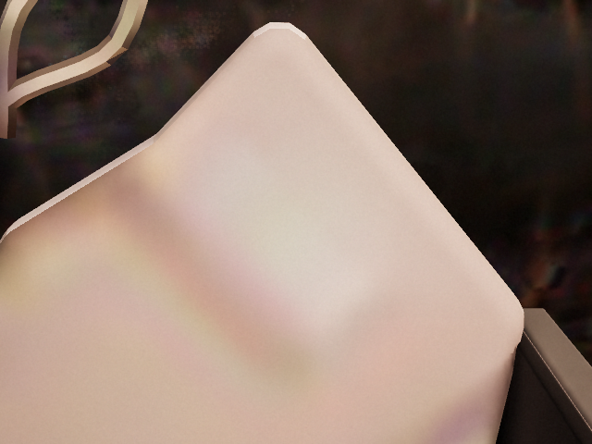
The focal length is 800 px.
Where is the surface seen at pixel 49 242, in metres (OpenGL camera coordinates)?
(-0.022, -0.002, -0.069)

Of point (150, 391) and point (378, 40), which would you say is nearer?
point (150, 391)

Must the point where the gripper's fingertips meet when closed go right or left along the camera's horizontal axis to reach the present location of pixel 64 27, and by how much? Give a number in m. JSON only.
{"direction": "left", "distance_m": 0.051}

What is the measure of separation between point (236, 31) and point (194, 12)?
0.012 meters

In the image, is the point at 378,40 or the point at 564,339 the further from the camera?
the point at 378,40

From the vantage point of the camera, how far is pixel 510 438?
76mm

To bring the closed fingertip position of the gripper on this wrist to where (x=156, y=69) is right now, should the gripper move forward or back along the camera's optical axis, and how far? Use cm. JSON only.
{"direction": "forward", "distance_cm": 12.0}

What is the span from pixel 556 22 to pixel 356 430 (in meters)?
0.167

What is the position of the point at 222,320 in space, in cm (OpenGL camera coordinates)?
(-0.7, -0.9, -7.2)

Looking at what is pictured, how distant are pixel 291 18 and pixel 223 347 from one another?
0.148 metres

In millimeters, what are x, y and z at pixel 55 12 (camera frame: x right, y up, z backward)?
(-61, 53, -200)

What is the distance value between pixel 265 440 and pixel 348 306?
16mm

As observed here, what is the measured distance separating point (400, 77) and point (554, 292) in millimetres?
77

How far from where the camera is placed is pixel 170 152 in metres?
0.067

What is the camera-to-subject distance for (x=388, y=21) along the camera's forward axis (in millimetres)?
209

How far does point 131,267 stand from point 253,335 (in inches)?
0.50

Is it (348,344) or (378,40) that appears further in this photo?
(378,40)

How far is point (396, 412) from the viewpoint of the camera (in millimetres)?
75

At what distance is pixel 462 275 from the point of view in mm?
71

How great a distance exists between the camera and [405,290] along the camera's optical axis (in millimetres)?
72

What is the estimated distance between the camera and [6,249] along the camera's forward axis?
2.74 inches

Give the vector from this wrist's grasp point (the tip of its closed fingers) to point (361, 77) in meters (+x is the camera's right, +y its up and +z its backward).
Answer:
(0.025, 0.054, -0.126)

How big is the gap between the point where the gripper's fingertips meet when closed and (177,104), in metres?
0.133

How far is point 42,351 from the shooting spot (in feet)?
0.238

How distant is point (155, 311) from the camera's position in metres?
0.071
